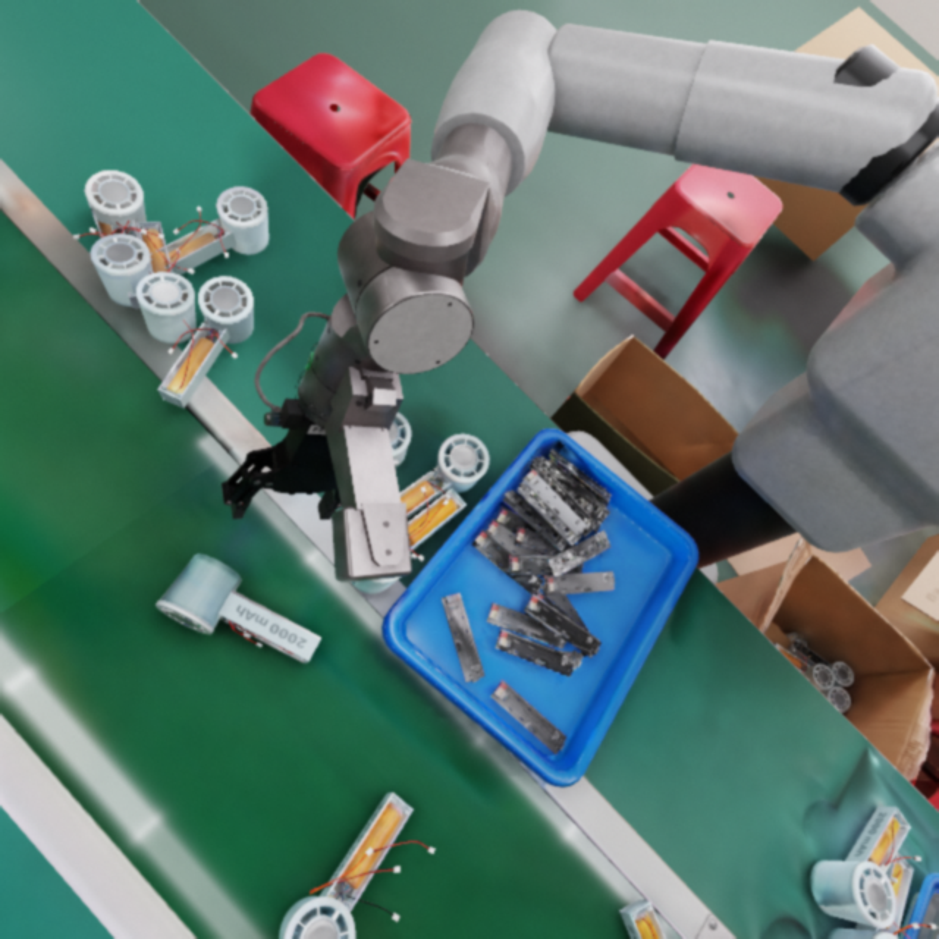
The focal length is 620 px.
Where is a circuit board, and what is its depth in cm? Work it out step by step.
Position in the image: (464, 641)
Opposite edges: (450, 595), (476, 682)
Size in the image = √((476 − 450)² + (682 − 595)²) = 91 px
Actual size ≈ 9.4 cm
Depth = focal length × actual size / size in the image = 620 × 9.4 / 91 = 64.0 cm
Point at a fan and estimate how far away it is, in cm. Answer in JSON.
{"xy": [383, 829], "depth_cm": 58.0}
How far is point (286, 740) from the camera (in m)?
0.61
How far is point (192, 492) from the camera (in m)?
0.67
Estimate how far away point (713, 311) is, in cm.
209.9
